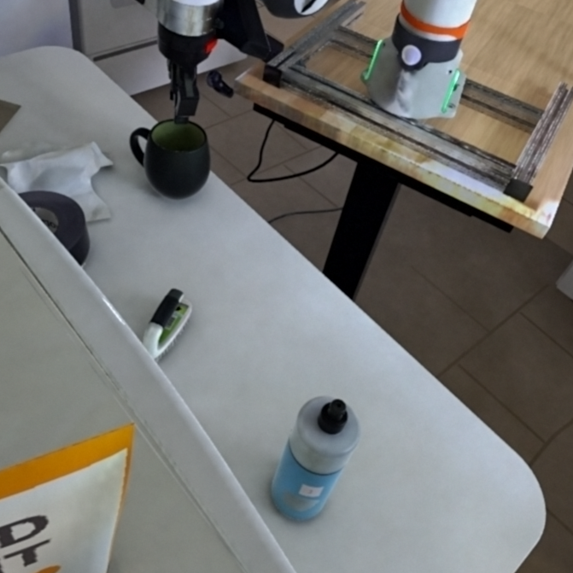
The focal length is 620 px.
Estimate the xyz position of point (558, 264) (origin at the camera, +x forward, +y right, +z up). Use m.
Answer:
(2.165, 0.939, 0.081)

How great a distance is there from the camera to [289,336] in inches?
34.07

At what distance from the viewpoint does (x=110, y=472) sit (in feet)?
0.759

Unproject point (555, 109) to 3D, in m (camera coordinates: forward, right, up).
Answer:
(1.200, 0.523, 0.346)

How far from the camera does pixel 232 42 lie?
78.4 centimetres

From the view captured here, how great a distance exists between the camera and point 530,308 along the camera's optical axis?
79.17 inches

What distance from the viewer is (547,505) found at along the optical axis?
1.599 meters

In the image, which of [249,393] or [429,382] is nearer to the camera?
[249,393]

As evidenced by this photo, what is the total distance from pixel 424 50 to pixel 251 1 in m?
0.317

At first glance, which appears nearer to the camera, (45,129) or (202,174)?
(202,174)

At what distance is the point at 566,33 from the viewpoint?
148.5cm

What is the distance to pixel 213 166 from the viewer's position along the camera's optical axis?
2195 mm

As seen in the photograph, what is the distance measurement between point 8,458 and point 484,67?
4.097 feet

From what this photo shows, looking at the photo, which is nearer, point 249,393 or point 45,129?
point 249,393

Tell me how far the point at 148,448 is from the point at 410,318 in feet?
5.129

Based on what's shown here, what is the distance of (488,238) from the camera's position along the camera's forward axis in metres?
2.189

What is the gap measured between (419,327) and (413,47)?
105.2cm
